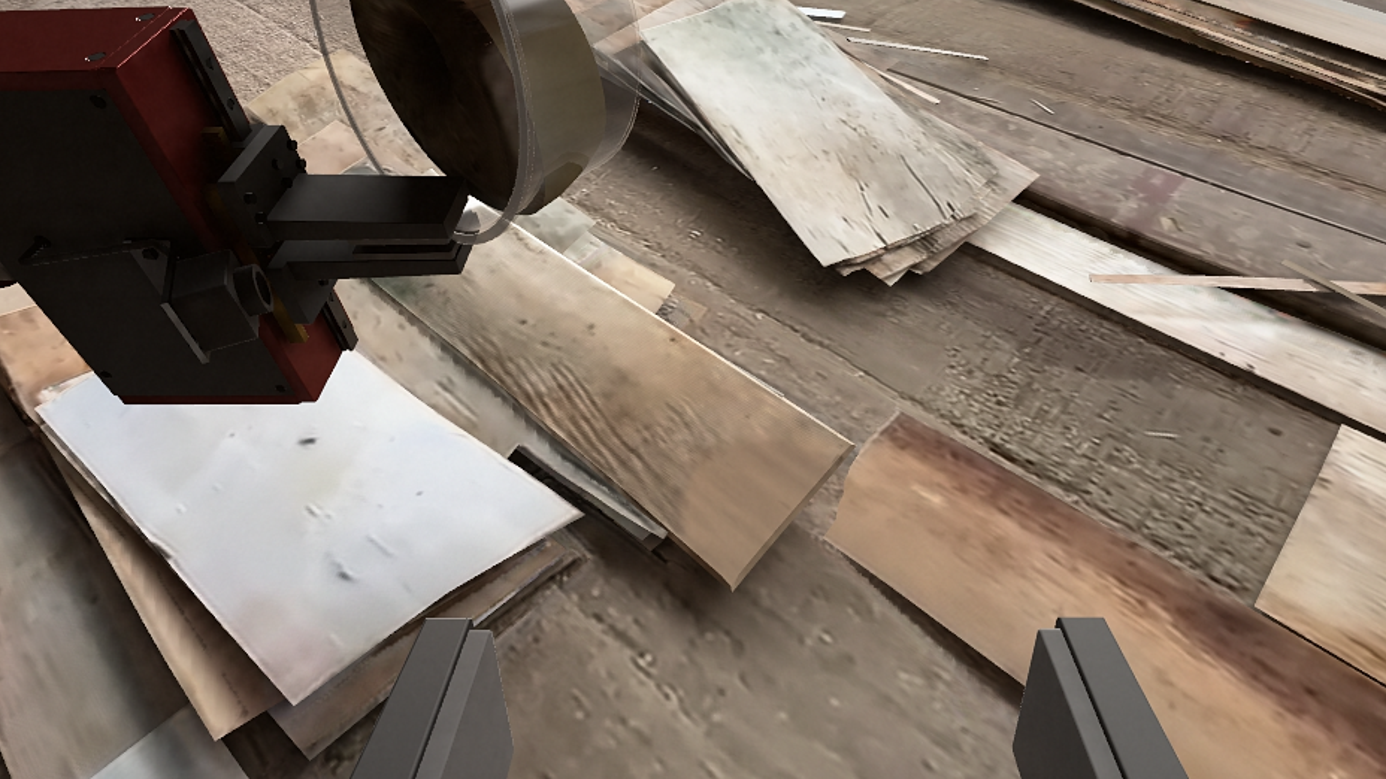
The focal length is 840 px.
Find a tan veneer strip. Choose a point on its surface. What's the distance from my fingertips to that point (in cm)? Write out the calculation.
Where the fingertips would meet: at (764, 689), depth ≈ 12.6 cm
Tan veneer strip: at (575, 376), depth ≈ 50.8 cm
Forward = object depth − fingertip depth = 50.8 − 12.6 = 38.2 cm
Right of the fingertips ≈ -10.5 cm
Down from the fingertips ≈ -1.3 cm
Distance = √(forward² + right² + down²) = √(38.2² + (-10.5)² + (-1.3)²) = 39.6 cm
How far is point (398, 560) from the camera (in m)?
0.420
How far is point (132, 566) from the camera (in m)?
0.429
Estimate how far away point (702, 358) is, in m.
0.504
